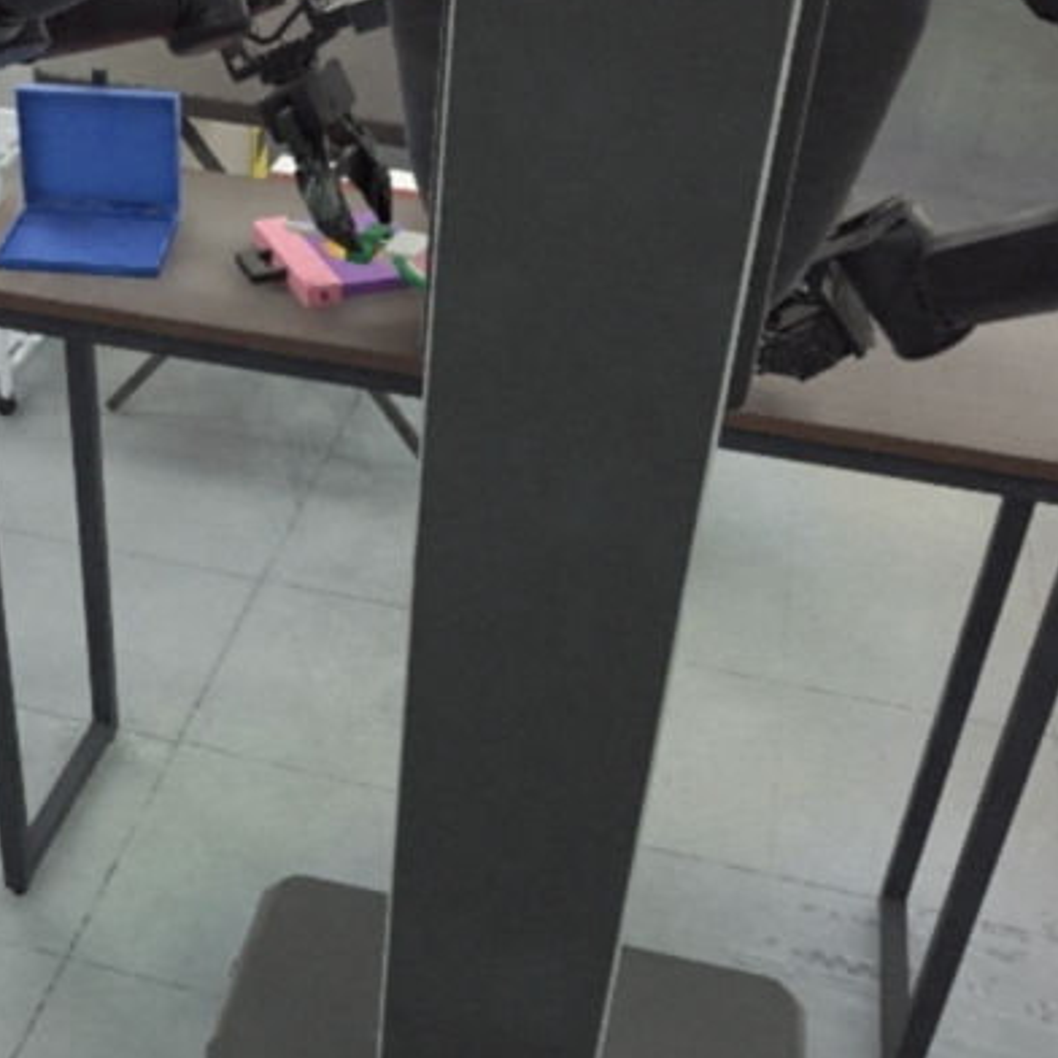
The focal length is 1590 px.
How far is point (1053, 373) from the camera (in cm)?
146.0
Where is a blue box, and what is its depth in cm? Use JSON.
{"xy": [103, 144], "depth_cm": 165.8}
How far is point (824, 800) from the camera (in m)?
2.241
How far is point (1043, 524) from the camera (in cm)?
281.6
